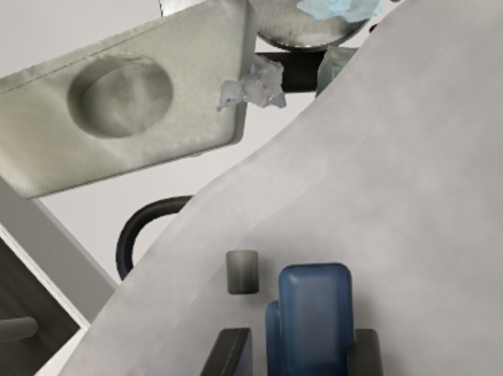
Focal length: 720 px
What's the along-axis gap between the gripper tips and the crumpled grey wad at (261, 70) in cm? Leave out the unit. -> 6.5
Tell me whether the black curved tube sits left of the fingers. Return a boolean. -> True
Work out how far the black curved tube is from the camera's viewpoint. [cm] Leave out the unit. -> 21.1
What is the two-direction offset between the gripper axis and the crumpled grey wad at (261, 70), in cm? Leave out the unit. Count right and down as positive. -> -1.3, -5.9
